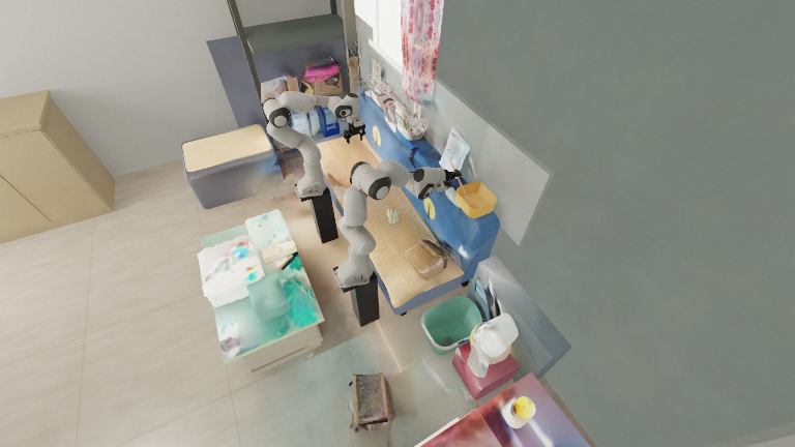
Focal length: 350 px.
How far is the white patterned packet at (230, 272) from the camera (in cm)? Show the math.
Actual span ≈ 35.7 cm
Opposite edges: (221, 244), (239, 299)
Span in pixels = √((239 − 221)² + (299 − 244)²) = 58 px
Distance from the camera = focal length × actual span ÷ span in pixels = 350 × 35.7 ÷ 58 = 215.4 cm
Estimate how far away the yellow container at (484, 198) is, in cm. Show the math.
Actual span ≈ 22.1 cm
Opposite edges: (463, 185), (487, 213)
Span in pixels = √((487 − 463)² + (213 − 185)²) = 37 px
Distance from the camera = focal length × actual span ÷ span in pixels = 350 × 22.1 ÷ 37 = 209.1 cm
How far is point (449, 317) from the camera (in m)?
2.410
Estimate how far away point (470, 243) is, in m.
2.068
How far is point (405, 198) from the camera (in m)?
2.669
